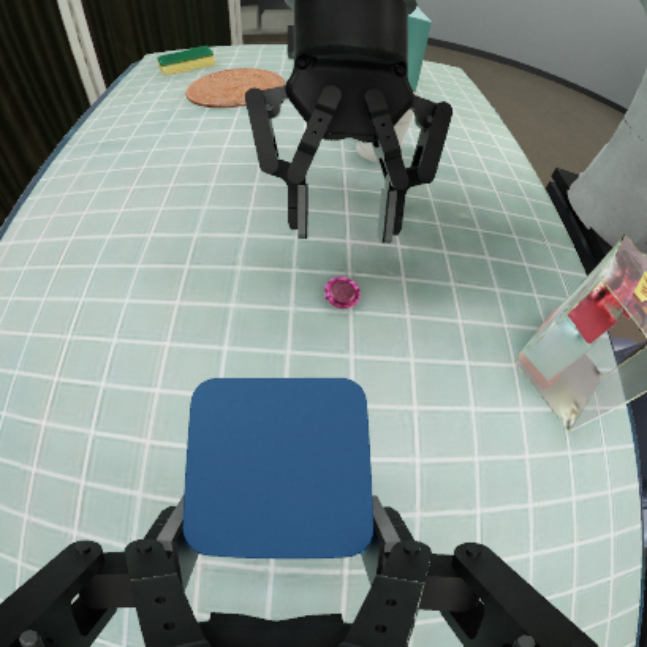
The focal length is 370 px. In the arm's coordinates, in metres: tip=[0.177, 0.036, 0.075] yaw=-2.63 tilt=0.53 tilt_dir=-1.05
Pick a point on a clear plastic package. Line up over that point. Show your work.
Clear plastic package: at (636, 350)
Going straight down, the gripper lands at: (282, 520)
Error right in the image ≈ 0.224 m
Error up in the image ≈ 0.069 m
Image right, in the arm's axes = (cos(yaw), sin(yaw)) = (cos(-2.63), sin(-2.63)) = (-0.872, -0.490)
Image up, in the arm's axes = (-sin(yaw), cos(yaw)) = (0.490, -0.872)
Move = error right × image right + error up × image up = 0.224 × (-0.872, -0.490) + 0.069 × (0.490, -0.872) = (-0.162, -0.170) m
New position = tip + move = (0.177, 0.036) + (-0.162, -0.170) = (0.015, -0.134) m
Distance to move = √((-0.162)² + (-0.170)²) = 0.235 m
Lined up before moving (within 0.02 m)? 0.235 ≥ 0.02, so no
